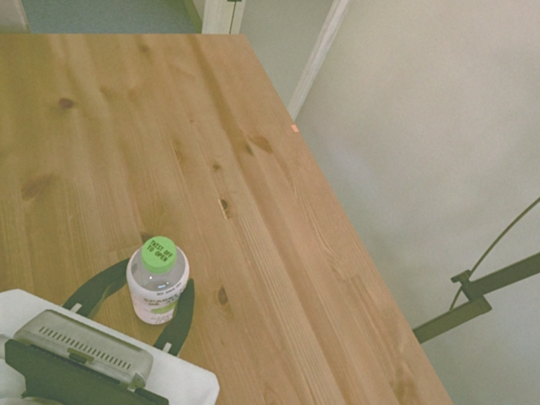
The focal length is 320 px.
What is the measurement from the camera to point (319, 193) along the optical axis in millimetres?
635

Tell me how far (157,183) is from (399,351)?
480 mm

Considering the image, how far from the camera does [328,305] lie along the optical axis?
1.715 ft

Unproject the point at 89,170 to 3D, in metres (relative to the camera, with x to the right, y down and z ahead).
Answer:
(-0.292, -0.052, 0.525)

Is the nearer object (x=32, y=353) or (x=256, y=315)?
(x=32, y=353)

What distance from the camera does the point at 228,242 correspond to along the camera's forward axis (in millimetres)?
529

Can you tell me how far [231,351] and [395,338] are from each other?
0.880 feet

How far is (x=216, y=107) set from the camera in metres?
0.672

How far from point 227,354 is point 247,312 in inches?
2.50

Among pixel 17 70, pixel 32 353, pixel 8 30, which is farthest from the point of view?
pixel 8 30

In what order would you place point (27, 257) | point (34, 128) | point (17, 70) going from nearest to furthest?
point (27, 257) → point (34, 128) → point (17, 70)

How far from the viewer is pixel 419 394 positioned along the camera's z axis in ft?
1.613

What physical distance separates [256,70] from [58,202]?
0.511 m

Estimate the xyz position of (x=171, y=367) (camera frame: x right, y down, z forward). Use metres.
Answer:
(-0.083, 0.139, 0.274)

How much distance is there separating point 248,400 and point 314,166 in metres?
0.427

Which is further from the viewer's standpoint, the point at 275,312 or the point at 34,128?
the point at 34,128

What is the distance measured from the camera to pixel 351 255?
1.913ft

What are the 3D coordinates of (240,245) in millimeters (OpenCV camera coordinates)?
(-48, 71, 532)

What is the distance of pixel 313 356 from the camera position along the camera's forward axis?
476 mm

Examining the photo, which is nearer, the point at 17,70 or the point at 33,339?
the point at 33,339

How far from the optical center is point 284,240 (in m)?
0.560

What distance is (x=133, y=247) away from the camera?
48.3 cm

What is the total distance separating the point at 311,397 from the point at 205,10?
1.859 m
